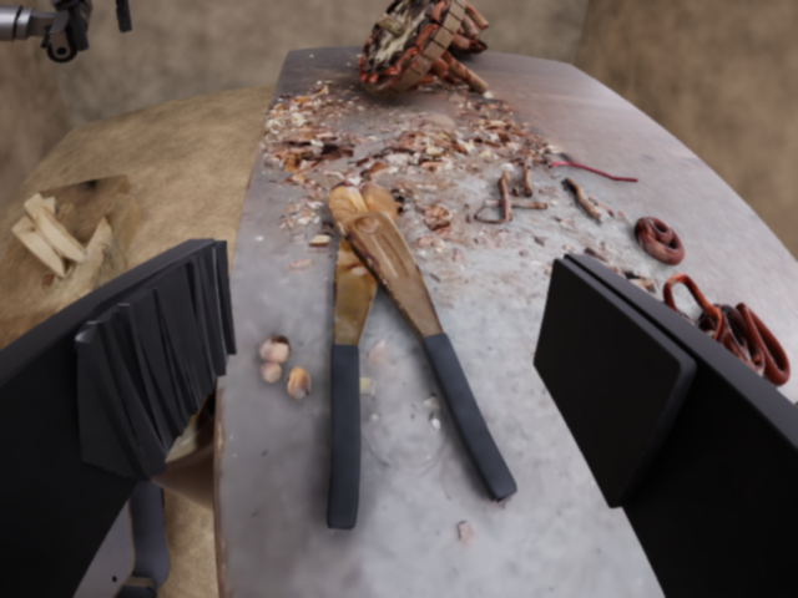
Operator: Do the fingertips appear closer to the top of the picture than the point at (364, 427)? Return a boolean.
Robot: true
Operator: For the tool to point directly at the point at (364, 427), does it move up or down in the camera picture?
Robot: down
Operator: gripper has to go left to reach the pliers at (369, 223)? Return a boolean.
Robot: true
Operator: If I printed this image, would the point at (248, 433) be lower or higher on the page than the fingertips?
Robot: lower
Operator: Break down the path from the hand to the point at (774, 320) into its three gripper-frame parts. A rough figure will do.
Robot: right 31 centimeters / down 6 centimeters / forward 11 centimeters
